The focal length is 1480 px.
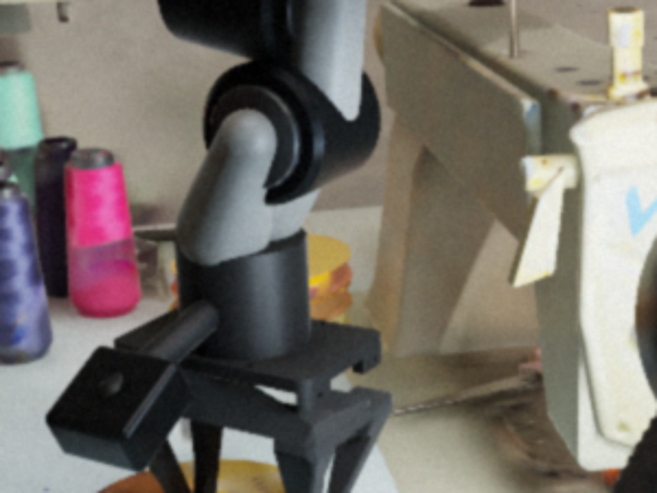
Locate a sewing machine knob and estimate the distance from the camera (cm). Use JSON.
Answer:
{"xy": [620, 82], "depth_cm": 59.2}

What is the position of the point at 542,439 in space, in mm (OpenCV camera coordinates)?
(113, 102, 800)

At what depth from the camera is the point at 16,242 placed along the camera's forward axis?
3.017 feet

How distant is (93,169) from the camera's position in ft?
3.253

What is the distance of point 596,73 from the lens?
653 millimetres

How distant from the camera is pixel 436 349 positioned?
3.036 ft

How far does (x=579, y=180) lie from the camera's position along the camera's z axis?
597 millimetres

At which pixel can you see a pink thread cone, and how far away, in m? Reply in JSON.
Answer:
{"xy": [88, 187], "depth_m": 0.990}

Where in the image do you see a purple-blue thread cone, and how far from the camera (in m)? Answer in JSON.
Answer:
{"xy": [18, 329], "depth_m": 0.928}

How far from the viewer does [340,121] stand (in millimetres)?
577

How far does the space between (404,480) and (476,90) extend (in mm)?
200

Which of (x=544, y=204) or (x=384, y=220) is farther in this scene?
(x=384, y=220)

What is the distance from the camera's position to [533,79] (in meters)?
0.654

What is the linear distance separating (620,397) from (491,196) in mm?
139

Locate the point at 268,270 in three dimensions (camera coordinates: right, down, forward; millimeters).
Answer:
(-25, 10, 608)

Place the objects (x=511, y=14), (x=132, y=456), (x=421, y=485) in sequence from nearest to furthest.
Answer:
(x=132, y=456)
(x=511, y=14)
(x=421, y=485)

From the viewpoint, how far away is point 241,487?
71.5cm

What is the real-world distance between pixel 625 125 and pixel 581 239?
0.048m

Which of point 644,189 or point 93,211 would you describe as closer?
point 644,189

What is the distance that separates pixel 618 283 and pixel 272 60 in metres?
0.163
